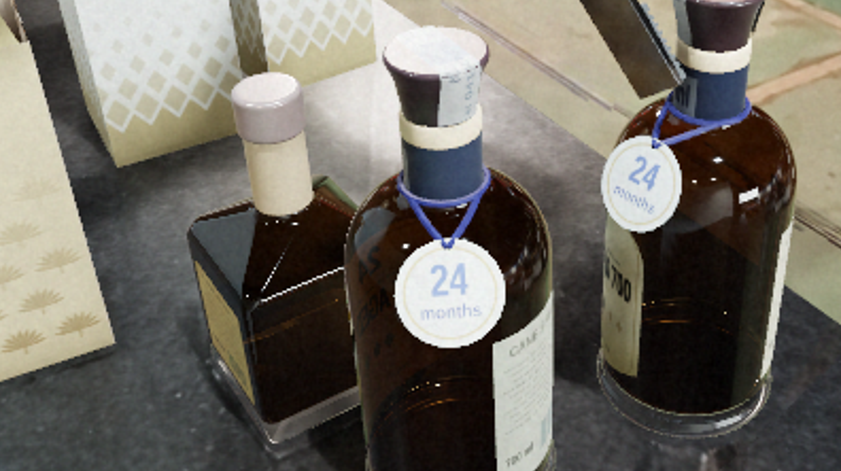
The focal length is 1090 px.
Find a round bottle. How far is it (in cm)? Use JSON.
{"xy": [725, 238], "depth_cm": 50.2}
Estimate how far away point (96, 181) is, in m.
0.78
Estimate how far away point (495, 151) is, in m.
0.81
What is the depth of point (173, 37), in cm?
77.3
